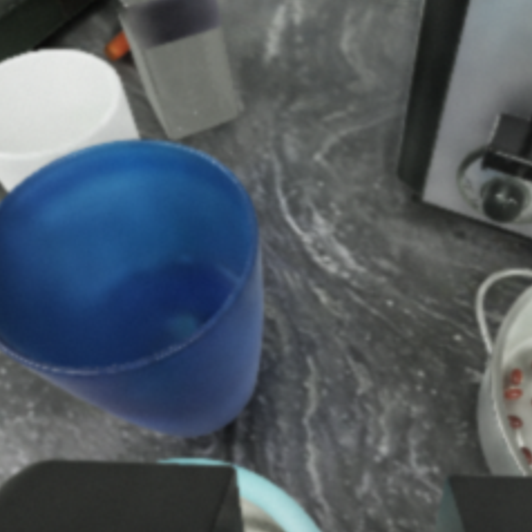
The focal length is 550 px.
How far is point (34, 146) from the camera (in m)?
0.295
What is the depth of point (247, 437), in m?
0.254
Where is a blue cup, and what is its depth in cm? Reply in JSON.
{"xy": [135, 305], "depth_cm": 25.1}
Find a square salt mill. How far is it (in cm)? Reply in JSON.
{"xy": [193, 88], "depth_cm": 32.6}
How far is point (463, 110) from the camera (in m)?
0.250
